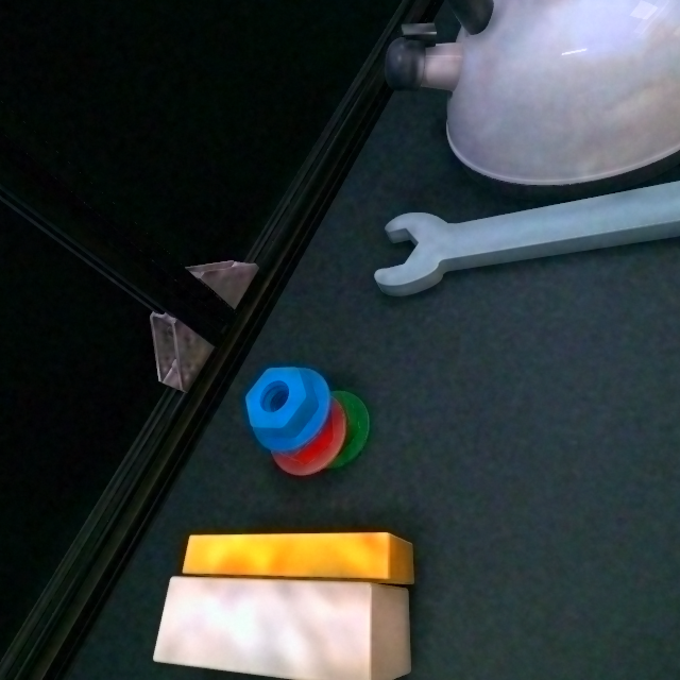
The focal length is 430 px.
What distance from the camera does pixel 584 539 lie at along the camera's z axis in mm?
130

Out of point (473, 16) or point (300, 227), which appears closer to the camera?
point (473, 16)

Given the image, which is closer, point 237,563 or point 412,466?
point 237,563

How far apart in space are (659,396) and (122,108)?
23.0cm

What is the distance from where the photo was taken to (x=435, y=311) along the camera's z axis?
0.19 meters

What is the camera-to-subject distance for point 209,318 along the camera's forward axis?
0.692ft

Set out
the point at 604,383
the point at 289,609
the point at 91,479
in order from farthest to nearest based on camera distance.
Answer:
1. the point at 91,479
2. the point at 604,383
3. the point at 289,609

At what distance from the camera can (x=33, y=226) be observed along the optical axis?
16.1 cm

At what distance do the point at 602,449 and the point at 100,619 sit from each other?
8.35 inches

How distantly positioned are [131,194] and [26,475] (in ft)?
0.41

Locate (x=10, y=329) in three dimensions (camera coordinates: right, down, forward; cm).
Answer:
(-12.4, -0.4, 16.1)

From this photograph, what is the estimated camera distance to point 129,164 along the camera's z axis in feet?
0.61

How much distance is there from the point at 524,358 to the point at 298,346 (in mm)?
106

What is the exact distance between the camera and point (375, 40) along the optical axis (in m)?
0.32

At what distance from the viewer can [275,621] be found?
0.391 feet

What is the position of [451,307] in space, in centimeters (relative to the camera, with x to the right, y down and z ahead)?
(4.9, -1.4, 19.1)

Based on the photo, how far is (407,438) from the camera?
0.555 ft
